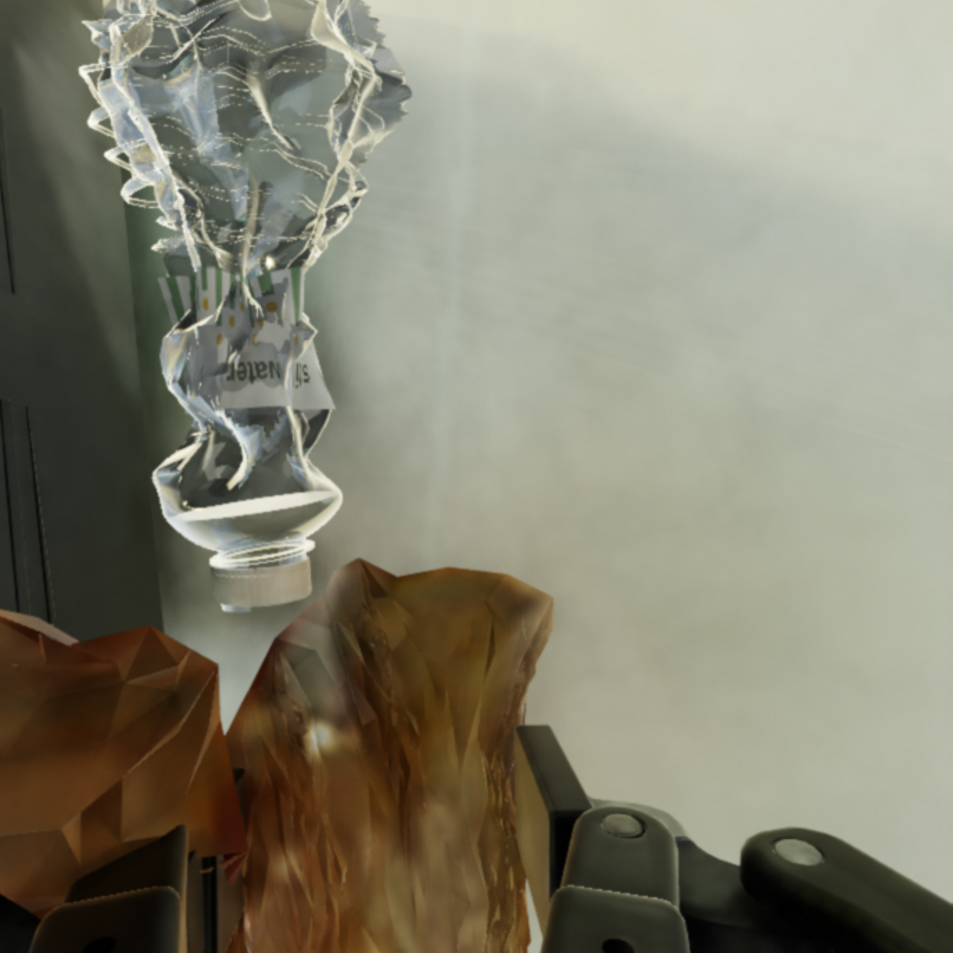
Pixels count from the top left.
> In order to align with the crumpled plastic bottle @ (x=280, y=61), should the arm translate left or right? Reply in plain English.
The answer is left.
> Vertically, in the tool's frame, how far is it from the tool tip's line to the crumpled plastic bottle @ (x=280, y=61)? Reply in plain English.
15.5 cm up.
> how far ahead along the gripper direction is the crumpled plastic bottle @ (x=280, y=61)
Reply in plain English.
Close to 2.6 cm.
